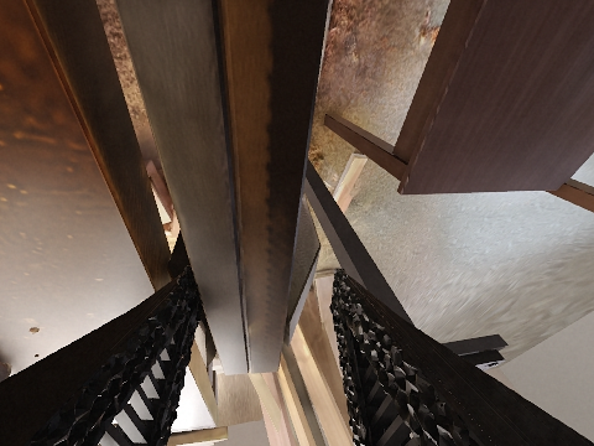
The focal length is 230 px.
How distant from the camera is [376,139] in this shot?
66.9 cm

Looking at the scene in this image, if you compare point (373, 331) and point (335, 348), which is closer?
point (373, 331)

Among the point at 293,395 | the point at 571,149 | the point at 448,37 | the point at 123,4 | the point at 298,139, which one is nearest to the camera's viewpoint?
the point at 123,4

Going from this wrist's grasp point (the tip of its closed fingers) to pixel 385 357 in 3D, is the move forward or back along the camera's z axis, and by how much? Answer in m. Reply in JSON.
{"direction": "back", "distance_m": 0.040}

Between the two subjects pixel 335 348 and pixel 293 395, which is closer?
pixel 293 395

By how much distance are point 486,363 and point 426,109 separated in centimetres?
42.6

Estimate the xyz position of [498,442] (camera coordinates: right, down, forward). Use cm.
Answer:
(2.7, 3.1, 3.7)

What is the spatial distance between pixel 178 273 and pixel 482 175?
64.9cm

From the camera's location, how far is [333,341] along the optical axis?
1.577m

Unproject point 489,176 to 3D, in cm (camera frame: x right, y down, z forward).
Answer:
(40.7, -10.2, 57.2)

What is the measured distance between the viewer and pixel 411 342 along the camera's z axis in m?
0.057

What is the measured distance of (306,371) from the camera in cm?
134.7

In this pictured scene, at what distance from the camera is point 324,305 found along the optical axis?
57.84 inches

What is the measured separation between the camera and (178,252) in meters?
0.131

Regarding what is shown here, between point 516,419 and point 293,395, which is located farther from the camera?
point 293,395

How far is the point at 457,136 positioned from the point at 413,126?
0.078 m

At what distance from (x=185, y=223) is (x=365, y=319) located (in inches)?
2.32

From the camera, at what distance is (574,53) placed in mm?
448

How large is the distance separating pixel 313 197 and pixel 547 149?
0.493 meters

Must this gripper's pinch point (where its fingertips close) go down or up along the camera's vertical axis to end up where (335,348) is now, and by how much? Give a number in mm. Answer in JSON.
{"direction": "down", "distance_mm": 820}

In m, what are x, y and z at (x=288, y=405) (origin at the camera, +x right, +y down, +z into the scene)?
(-0.069, 0.994, 1.262)

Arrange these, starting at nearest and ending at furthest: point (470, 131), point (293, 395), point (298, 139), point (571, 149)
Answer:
point (298, 139), point (470, 131), point (571, 149), point (293, 395)

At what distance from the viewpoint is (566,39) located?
1.403 ft

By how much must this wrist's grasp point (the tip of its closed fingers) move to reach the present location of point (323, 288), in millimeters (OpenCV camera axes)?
(145, 367, 1331)

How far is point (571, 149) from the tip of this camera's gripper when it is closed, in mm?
788

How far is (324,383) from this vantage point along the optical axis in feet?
4.298

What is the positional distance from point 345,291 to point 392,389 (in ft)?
0.107
